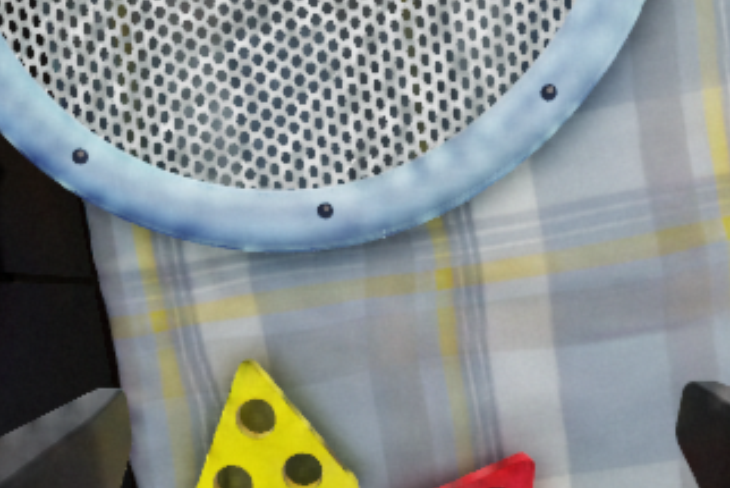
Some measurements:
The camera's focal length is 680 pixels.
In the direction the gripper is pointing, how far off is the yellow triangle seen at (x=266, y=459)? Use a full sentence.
The remaining forward travel before the fingers are even with the yellow triangle seen at (x=266, y=459) is 8 cm.
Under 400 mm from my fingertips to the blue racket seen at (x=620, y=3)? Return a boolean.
True
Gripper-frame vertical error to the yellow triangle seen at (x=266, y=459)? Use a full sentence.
The gripper's vertical error to the yellow triangle seen at (x=266, y=459), expressed in its own frame, is 6 cm down.
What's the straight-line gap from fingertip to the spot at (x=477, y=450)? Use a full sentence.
The distance separating the spot at (x=477, y=450) from the fingertips is 11 cm.
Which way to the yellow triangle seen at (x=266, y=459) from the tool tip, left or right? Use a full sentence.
With the gripper as reference, the yellow triangle seen at (x=266, y=459) sits to the left.
